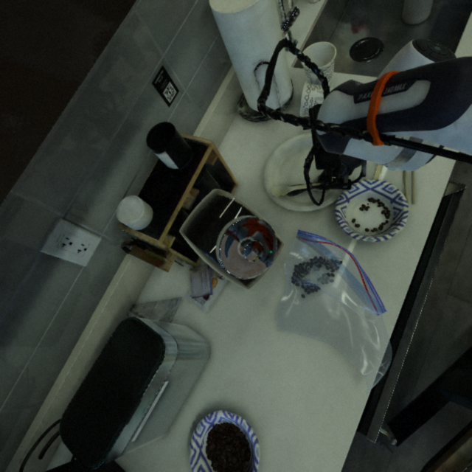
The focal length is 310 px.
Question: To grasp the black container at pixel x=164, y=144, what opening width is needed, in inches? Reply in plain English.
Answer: 2.6 in or so.

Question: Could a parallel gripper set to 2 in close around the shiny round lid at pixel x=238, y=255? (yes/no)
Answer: No

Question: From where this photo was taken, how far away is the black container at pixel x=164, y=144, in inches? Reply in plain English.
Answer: Roughly 26.9 in from the viewpoint.

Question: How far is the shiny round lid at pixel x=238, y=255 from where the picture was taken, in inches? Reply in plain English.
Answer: Depth: 24.2 in.

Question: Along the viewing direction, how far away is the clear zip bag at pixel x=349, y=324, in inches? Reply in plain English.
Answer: 24.2 in.

